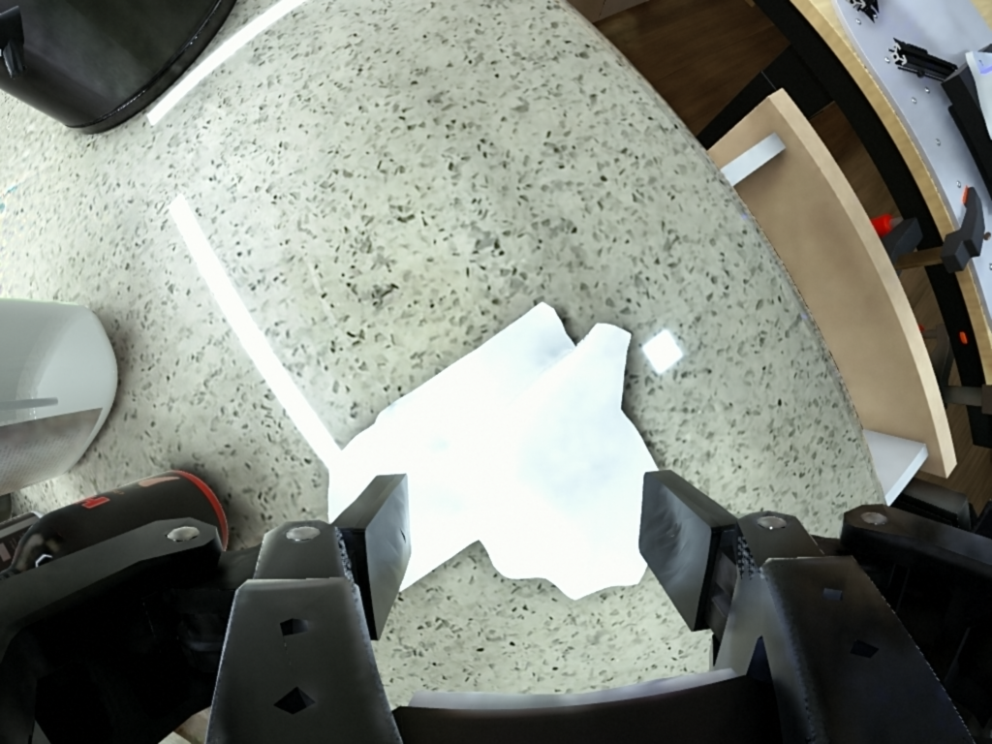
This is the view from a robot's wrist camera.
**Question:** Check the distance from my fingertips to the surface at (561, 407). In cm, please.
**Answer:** 5.5 cm.

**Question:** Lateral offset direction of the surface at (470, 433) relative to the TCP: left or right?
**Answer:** Left.

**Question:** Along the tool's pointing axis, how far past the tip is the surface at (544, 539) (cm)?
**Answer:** 5.4 cm.

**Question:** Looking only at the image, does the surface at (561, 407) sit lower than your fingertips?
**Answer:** No.

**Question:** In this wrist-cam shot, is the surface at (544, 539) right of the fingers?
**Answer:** Yes.

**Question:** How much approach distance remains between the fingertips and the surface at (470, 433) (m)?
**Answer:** 0.059 m.

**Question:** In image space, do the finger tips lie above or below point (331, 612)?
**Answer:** Above.

